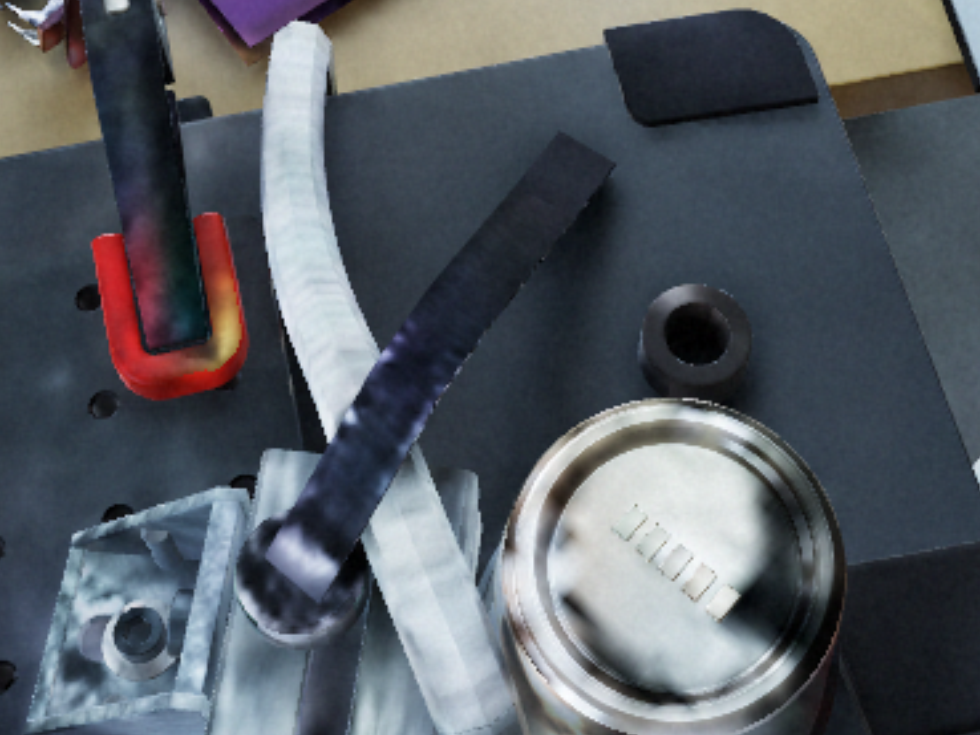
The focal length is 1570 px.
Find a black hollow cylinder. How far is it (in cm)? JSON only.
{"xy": [736, 335], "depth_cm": 34.6}
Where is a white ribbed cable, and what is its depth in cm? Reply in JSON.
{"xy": [301, 264], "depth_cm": 31.6}
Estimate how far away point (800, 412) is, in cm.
35.1
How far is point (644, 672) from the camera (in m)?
0.249
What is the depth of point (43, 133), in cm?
50.8
